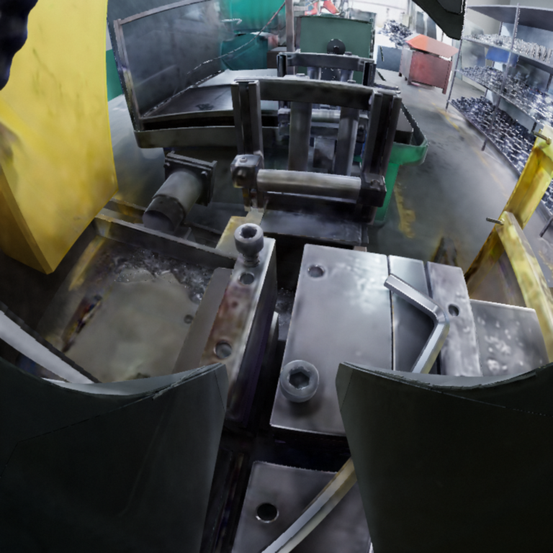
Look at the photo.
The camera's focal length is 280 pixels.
**Question:** Nearer to camera: the grey small motor near x=175, y=202, or the socket bolt near x=300, y=381?
**Answer:** The socket bolt

**Question:** Find the depth of point x=315, y=471.
**Answer:** 0.095 m

**Question:** Checking: how far is point x=510, y=344 from my camera right now?
**Answer:** 0.139 m

**Question:** Between point x=329, y=477 and point x=307, y=109, which is at greater depth?
**Answer:** Point x=307, y=109

**Question:** Tell me how far into the scene point x=194, y=137 sits, measured from the camera.
**Answer:** 1.221 m

**Question:** Can you tell how far point x=345, y=146 is from the camera?
**Answer:** 0.421 m

**Question:** What's the depth to point x=338, y=485?
**Answer:** 0.083 m

**Question:** what is distance between the socket bolt near x=300, y=381 and the grey small motor near x=175, y=202
**Answer:** 0.727 m

